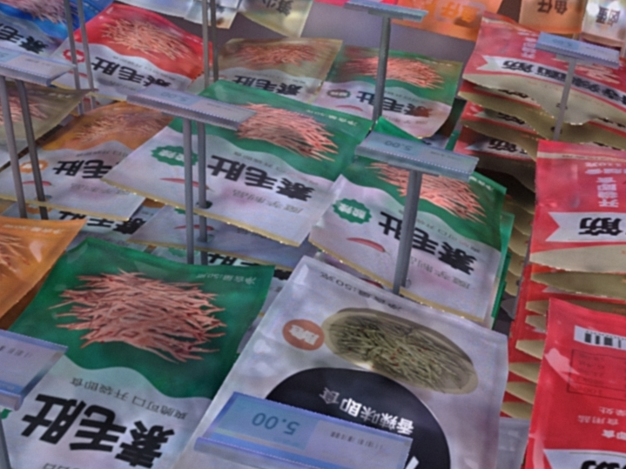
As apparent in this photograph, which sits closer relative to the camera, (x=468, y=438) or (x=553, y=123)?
(x=468, y=438)

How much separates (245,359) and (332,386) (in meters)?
0.057

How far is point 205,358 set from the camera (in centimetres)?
58.8

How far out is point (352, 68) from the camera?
3.742ft

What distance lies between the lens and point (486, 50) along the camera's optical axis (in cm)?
102.1

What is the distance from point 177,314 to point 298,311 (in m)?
0.087

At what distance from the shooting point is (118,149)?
840mm

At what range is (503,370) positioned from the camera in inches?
23.34

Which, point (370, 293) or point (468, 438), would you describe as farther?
point (370, 293)

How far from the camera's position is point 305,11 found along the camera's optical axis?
1.270 m

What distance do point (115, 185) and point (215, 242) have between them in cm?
8.9

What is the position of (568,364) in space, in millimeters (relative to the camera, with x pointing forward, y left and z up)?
(522, -155, -79)

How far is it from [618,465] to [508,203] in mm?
613

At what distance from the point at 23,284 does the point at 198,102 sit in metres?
0.178

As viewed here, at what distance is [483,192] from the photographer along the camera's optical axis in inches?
34.34

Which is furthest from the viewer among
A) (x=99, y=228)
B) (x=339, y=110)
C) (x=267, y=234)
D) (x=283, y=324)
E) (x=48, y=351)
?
(x=339, y=110)

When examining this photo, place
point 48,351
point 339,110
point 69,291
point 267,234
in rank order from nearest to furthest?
point 48,351, point 69,291, point 267,234, point 339,110

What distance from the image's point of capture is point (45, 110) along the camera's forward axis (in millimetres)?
945

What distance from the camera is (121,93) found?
110.9 cm

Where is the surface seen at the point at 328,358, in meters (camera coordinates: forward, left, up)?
(0.562, -0.010, -0.080)

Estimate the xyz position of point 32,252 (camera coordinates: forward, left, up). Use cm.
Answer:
(65.7, 20.0, -1.4)

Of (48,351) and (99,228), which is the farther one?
(99,228)

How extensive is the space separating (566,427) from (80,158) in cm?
54.2
